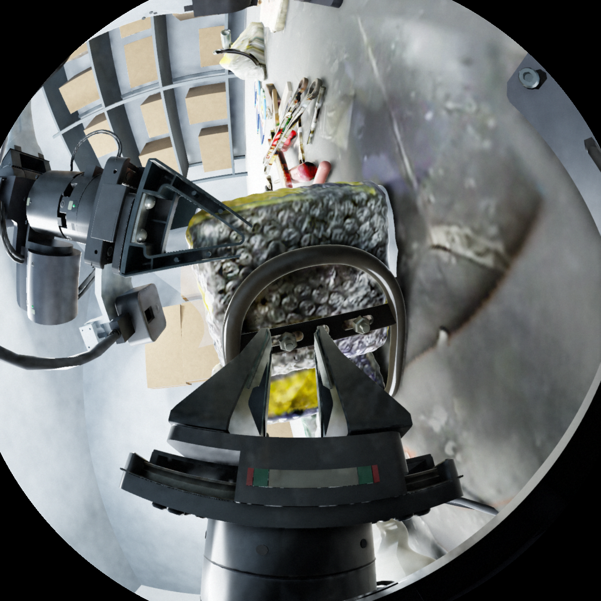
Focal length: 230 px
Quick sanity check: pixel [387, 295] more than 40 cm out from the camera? No.
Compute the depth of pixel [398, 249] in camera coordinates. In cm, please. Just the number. 15.5
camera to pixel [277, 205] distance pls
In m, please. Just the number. 0.130
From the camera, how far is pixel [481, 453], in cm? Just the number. 8.5
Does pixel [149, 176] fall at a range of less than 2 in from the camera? No.
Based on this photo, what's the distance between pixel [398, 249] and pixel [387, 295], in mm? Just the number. 36
